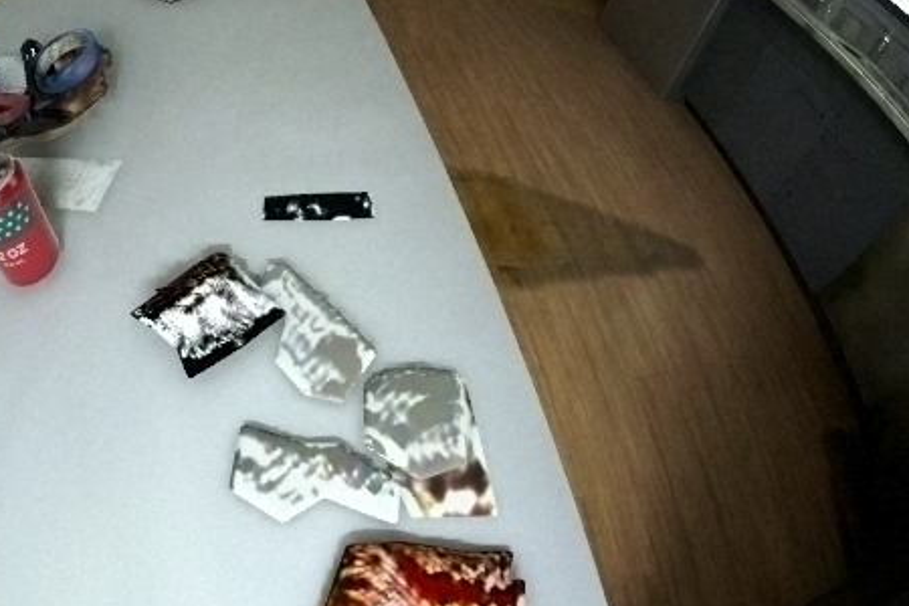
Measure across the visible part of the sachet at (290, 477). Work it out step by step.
Actual size ≈ 12.6 cm
Edges: (232, 466), (399, 499)
Size in pixels = √((399 - 232)² + (499 - 466)²) = 170 px
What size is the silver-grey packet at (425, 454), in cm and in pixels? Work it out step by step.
Actual size ≈ 12.4 cm
Edges: (403, 368), (441, 516)
Size in pixels = √((441 - 403)² + (516 - 368)²) = 153 px
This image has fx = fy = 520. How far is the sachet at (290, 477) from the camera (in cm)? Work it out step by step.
Distance from the camera = focal length × actual size / size in pixels = 520 × 12.6 / 170 = 38.5 cm
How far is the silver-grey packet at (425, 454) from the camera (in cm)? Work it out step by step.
Distance from the camera = focal length × actual size / size in pixels = 520 × 12.4 / 153 = 42.1 cm
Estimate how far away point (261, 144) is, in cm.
54.5
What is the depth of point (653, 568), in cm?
110.3
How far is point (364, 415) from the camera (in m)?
0.405
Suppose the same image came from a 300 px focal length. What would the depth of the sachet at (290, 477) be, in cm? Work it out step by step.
Distance from the camera = focal length × actual size / size in pixels = 300 × 12.6 / 170 = 22.2 cm
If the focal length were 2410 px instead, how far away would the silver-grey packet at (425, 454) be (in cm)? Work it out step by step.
Distance from the camera = focal length × actual size / size in pixels = 2410 × 12.4 / 153 = 195.3 cm
